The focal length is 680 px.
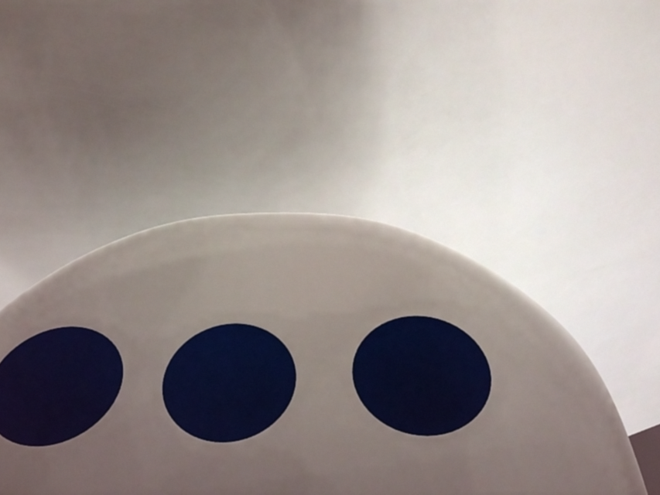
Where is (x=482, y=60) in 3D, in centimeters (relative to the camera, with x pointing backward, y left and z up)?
(-16.4, -3.7, 4.5)

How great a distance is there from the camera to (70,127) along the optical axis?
142 millimetres

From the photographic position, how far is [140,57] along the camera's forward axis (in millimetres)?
134

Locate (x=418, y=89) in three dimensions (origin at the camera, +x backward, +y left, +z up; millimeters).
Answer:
(-165, -21, 38)

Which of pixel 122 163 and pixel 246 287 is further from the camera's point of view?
pixel 122 163

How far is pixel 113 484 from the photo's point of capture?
0.223ft

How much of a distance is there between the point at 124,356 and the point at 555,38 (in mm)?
133

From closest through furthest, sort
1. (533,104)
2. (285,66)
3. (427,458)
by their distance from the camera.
(427,458), (285,66), (533,104)

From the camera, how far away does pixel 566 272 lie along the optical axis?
10.96 inches

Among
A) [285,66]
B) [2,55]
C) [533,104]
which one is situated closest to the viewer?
[2,55]

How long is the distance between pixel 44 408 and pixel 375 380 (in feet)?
0.119

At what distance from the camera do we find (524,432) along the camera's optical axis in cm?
7.1

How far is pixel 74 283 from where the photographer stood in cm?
8.4

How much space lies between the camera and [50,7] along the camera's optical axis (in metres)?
0.120

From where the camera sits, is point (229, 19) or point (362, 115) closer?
point (229, 19)

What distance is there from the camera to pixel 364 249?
88 millimetres

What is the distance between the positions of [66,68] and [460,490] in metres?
0.107

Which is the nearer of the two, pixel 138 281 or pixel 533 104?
pixel 138 281

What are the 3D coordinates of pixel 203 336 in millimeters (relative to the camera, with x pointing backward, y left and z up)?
(-80, 15, -10)

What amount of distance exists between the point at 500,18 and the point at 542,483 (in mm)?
116

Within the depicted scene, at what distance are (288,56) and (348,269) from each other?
2.92 inches

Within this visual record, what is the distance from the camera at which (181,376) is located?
0.250 ft

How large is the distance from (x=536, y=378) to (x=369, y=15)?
93mm
